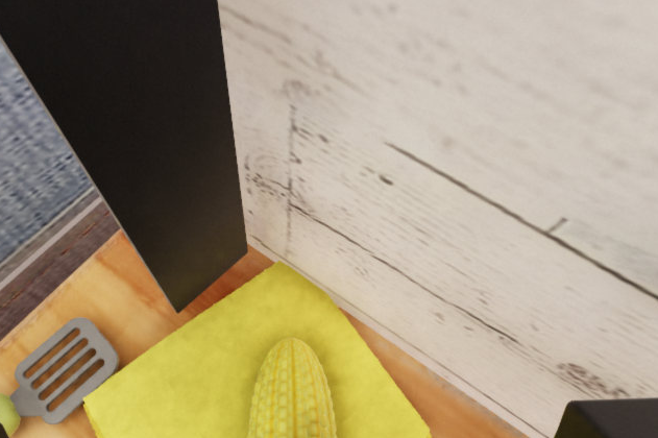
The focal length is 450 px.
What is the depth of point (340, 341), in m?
0.20
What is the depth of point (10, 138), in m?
0.18
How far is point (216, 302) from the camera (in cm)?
20.4
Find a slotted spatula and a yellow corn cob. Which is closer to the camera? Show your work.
Slotted spatula: pixel (25, 398), depth: about 18.3 cm
Yellow corn cob: pixel (284, 429), depth: about 15.4 cm
Depths: 15.4 < 18.3
Closer to the camera: yellow corn cob
